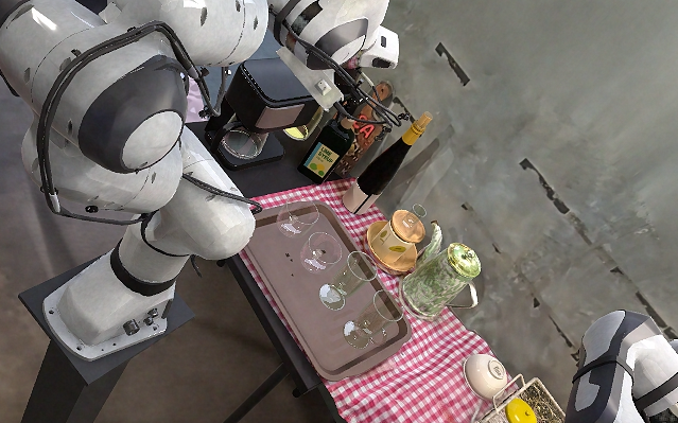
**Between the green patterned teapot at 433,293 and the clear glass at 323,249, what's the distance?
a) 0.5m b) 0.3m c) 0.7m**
b

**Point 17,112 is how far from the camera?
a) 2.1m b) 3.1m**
a

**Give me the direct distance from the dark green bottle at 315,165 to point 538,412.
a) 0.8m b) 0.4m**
a

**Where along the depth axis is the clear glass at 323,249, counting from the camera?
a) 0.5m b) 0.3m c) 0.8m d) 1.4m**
d

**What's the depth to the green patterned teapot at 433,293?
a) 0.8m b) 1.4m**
b

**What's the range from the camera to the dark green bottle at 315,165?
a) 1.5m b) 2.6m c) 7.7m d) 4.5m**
a

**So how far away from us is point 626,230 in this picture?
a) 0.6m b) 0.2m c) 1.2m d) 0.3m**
c

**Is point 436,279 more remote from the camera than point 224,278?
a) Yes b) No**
b

